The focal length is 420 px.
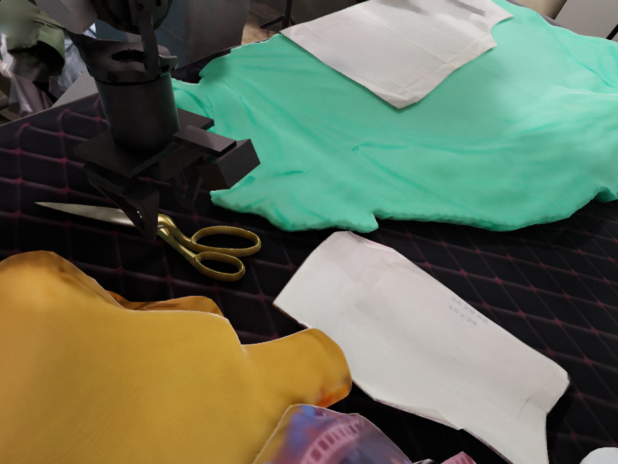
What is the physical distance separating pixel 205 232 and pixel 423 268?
10.34 inches

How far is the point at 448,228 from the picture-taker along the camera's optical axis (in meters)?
0.573

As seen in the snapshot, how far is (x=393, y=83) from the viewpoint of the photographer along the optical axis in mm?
774

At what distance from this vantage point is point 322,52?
2.558 feet

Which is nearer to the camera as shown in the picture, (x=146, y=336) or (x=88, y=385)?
(x=88, y=385)

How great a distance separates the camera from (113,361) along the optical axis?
0.223 m

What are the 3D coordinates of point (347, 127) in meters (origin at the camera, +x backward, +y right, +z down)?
(-0.656, 0.059, -0.163)

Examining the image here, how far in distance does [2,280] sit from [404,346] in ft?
1.127

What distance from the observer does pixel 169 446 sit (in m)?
0.225

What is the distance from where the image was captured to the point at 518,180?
657 mm

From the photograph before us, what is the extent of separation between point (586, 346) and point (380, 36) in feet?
2.272

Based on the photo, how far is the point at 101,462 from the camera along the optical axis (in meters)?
0.211

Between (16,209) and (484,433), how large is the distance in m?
0.486

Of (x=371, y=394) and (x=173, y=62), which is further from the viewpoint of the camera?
(x=371, y=394)

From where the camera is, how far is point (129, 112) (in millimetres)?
316

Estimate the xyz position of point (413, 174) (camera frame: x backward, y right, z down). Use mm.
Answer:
(-616, 151, -84)

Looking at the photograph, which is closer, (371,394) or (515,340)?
(371,394)

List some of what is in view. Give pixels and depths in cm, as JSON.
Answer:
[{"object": "green fabric", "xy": [314, 136], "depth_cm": 62.0}, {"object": "gold-handled scissors", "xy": [219, 255], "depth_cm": 43.6}]
